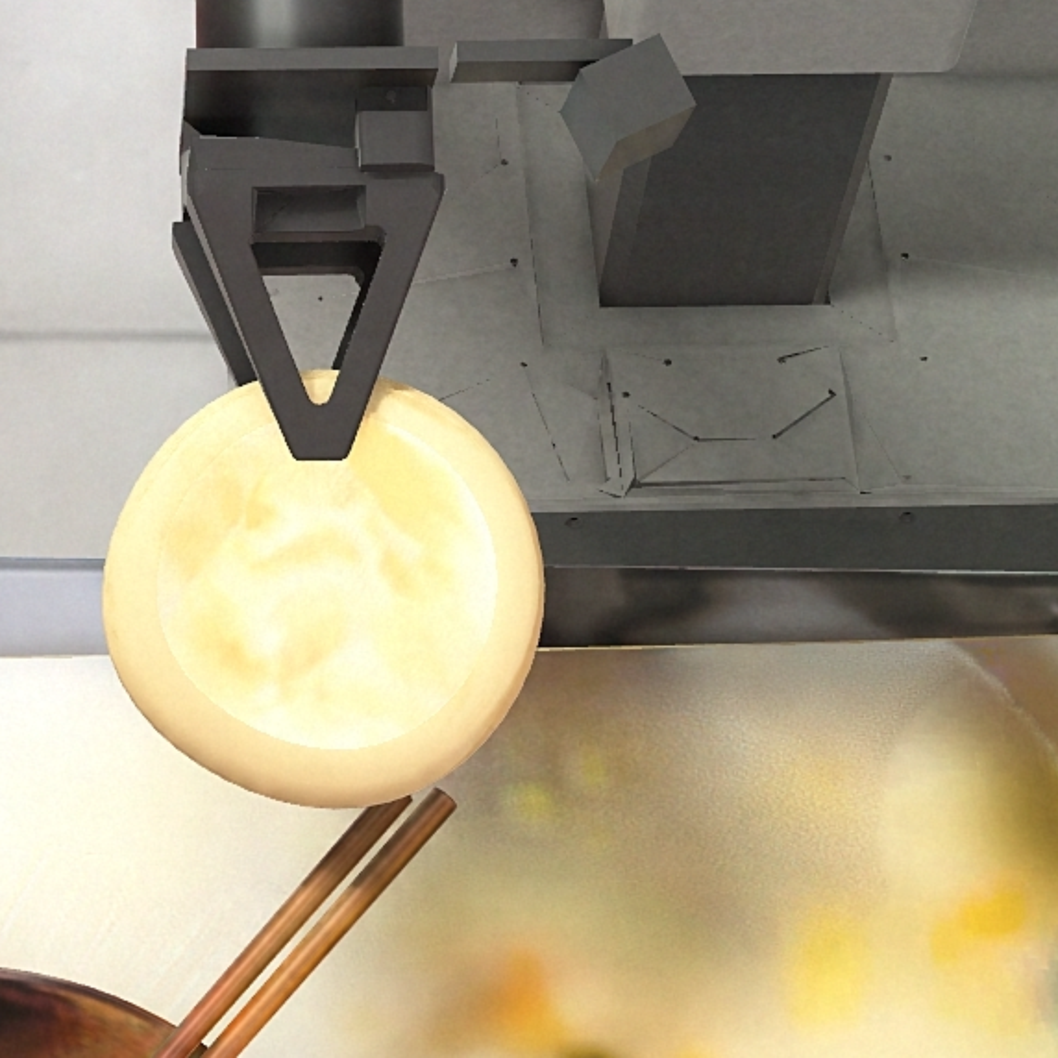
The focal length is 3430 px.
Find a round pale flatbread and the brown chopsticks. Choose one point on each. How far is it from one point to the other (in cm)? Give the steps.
Round pale flatbread: at (250, 583), depth: about 89.2 cm
Brown chopsticks: at (376, 885), depth: about 92.2 cm
Gap in the image plane: about 9.0 cm
Depth gap = 92.2 - 89.2 = 3.0 cm
Straight-line distance = sqrt(gap in the image plane^2 + depth gap^2) = sqrt(9.0^2 + 3.0^2) = 9.5 cm
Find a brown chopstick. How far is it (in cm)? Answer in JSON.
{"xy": [317, 894], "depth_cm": 92.3}
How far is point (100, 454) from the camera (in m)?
2.034
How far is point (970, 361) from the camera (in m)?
1.790
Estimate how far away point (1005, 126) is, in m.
1.878
